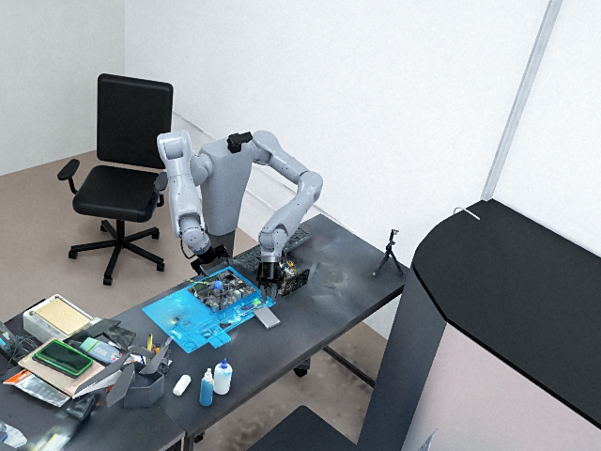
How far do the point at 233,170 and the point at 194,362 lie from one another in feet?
2.642

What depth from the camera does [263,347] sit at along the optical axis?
254.9cm

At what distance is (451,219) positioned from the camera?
2.835 meters

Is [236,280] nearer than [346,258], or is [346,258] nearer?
[236,280]

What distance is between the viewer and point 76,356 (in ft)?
7.586

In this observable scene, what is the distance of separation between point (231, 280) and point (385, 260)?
0.697m

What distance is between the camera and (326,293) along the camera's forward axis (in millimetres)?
2863

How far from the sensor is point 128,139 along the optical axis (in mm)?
3964

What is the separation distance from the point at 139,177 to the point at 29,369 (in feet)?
6.099

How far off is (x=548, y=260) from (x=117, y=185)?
2385mm

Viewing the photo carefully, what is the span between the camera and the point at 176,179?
91.73 inches

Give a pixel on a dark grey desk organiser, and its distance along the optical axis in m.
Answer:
[138,392], 2.190 m

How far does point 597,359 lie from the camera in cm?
223.8

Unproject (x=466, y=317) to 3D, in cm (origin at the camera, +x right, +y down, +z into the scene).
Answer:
(57.4, 31.7, 232.0)

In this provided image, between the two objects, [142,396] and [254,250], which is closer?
[142,396]

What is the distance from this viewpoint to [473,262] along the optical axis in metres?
2.596

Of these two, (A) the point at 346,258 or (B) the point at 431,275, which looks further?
(A) the point at 346,258

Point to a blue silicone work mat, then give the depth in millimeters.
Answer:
[177,313], 2629 millimeters

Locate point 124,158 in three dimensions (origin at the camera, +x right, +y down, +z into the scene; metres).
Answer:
(-1.064, -0.406, 4.019)

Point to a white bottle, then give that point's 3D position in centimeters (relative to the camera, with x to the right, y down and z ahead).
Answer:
[225, 376], at (-25.6, 51.6, 228.2)
